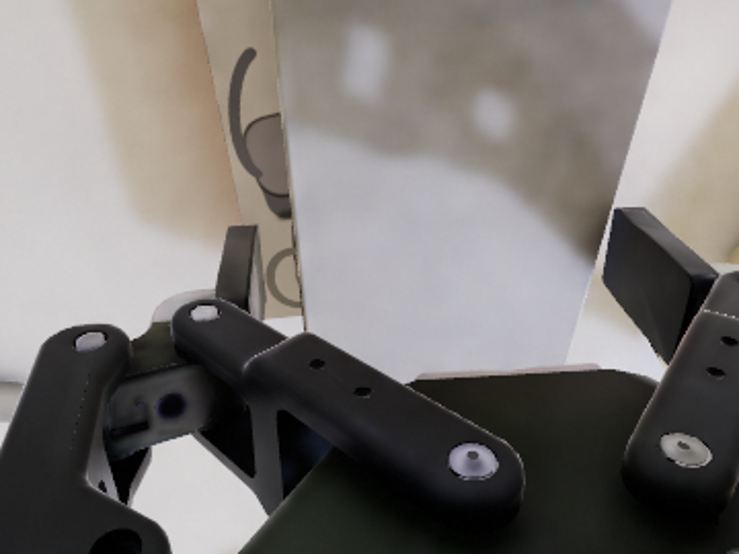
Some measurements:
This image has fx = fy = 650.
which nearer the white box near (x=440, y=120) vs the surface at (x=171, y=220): the white box near (x=440, y=120)
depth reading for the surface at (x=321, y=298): 17 centimetres
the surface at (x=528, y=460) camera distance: 9 centimetres
